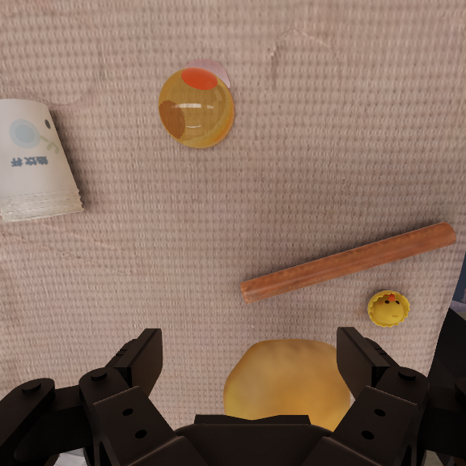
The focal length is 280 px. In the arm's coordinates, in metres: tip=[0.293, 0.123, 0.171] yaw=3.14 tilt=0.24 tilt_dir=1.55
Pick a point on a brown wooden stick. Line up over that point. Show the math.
Brown wooden stick: at (434, 238)
Spot straight below the gripper: (245, 227)
Error right in the picture: about 0.199 m
Error up in the picture: about -0.008 m
Picture right, in the arm's axes = (cos(yaw), sin(yaw)) = (cos(3.14), sin(3.14)) = (-1.000, 0.002)
Picture up, in the arm's axes = (-sin(yaw), cos(yaw)) = (-0.002, -1.000)
Move = error right * picture right + error up * picture up = 0.199 * (-1.000, 0.002) + (-0.008) * (-0.002, -1.000) = (-0.199, 0.008) m
New position = tip + move = (0.293, 0.123) + (-0.199, 0.008) = (0.094, 0.131) m
Length of the move = sqrt((-0.199)^2 + 0.008^2) = 0.199 m
Lined up already (within 0.02 m)? 0.199 >= 0.02, so no
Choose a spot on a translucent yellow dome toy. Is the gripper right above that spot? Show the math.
Translucent yellow dome toy: at (213, 86)
Spot straight below the gripper: (245, 227)
Error right in the picture: about -0.024 m
Error up in the picture: about 0.141 m
Picture right, in the arm's axes = (cos(yaw), sin(yaw)) = (cos(3.14), sin(3.14)) = (-1.000, 0.002)
Picture up, in the arm's axes = (-sin(yaw), cos(yaw)) = (-0.002, -1.000)
Move = error right * picture right + error up * picture up = -0.024 * (-1.000, 0.002) + 0.141 * (-0.002, -1.000) = (0.024, -0.141) m
New position = tip + move = (0.293, 0.123) + (0.024, -0.141) = (0.317, -0.018) m
Length of the move = sqrt(0.024^2 + (-0.141)^2) = 0.143 m
Lined up (within 0.02 m)? 0.143 >= 0.02, so no
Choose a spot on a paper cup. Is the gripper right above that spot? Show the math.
Paper cup: at (19, 207)
Spot straight below the gripper: (245, 227)
Error right in the picture: about -0.203 m
Error up in the picture: about 0.045 m
Picture right, in the arm's axes = (cos(yaw), sin(yaw)) = (cos(3.14), sin(3.14)) = (-1.000, 0.002)
Picture up, in the arm's axes = (-sin(yaw), cos(yaw)) = (-0.002, -1.000)
Move = error right * picture right + error up * picture up = -0.203 * (-1.000, 0.002) + 0.045 * (-0.002, -1.000) = (0.203, -0.045) m
New position = tip + move = (0.293, 0.123) + (0.203, -0.045) = (0.496, 0.078) m
Length of the move = sqrt(0.203^2 + (-0.045)^2) = 0.208 m
Lined up (within 0.02 m)? 0.208 >= 0.02, so no
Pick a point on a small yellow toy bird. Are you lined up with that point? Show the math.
Small yellow toy bird: at (388, 312)
Spot straight below the gripper: (245, 227)
Error right in the picture: about 0.161 m
Error up in the picture: about -0.095 m
Picture right, in the arm's axes = (cos(yaw), sin(yaw)) = (cos(3.14), sin(3.14)) = (-1.000, 0.002)
Picture up, in the arm's axes = (-sin(yaw), cos(yaw)) = (-0.002, -1.000)
Move = error right * picture right + error up * picture up = 0.161 * (-1.000, 0.002) + (-0.095) * (-0.002, -1.000) = (-0.161, 0.095) m
New position = tip + move = (0.293, 0.123) + (-0.161, 0.095) = (0.132, 0.218) m
Length of the move = sqrt((-0.161)^2 + 0.095^2) = 0.187 m
Lined up (within 0.02 m)? 0.187 >= 0.02, so no
